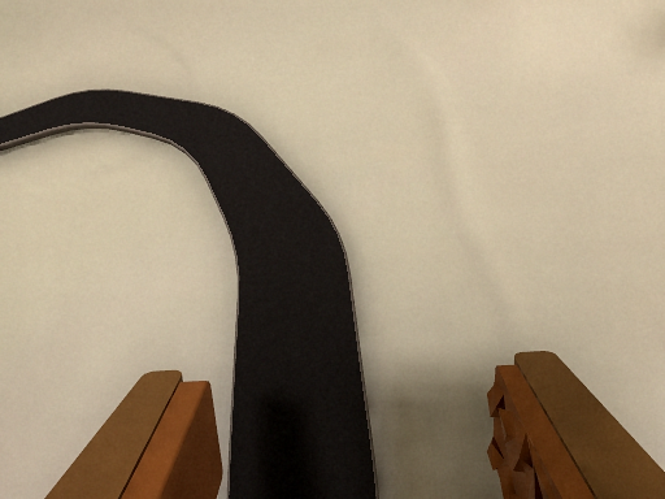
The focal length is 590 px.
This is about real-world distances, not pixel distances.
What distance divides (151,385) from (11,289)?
0.230 feet

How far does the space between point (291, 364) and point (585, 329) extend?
2.10 inches

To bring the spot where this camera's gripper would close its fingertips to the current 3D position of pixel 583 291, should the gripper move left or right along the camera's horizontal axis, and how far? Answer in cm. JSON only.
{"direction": "right", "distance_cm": 4.4}

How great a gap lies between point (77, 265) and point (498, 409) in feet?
0.289

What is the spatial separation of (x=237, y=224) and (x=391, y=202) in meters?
0.030

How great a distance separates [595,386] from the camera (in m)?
0.105

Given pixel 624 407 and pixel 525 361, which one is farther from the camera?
pixel 624 407

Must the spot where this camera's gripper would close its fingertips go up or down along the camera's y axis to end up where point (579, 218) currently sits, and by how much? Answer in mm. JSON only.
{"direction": "up", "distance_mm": 24}

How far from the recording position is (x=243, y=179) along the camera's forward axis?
11.4cm

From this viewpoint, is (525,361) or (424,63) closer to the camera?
(525,361)

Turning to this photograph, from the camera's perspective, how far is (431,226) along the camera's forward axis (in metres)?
0.113

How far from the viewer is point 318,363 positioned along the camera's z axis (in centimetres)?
10.6

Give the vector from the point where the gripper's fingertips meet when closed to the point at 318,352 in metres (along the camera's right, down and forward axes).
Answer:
(-0.004, 0.000, 0.042)

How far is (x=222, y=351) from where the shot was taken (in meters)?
0.110

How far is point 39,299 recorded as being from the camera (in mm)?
115

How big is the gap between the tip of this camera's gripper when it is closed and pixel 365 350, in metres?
0.045

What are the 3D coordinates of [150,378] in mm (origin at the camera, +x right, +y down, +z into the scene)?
(-19, 14, 62)

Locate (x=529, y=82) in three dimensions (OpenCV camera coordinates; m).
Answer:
(0.039, -0.033, 0.118)

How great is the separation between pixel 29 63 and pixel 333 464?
10.3cm

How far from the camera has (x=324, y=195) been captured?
11.6 cm

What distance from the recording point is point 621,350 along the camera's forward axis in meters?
0.106

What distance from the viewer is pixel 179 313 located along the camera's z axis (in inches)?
4.42

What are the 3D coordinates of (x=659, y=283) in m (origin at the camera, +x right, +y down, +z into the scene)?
(0.060, 0.006, 0.108)

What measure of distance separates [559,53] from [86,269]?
10.3 centimetres
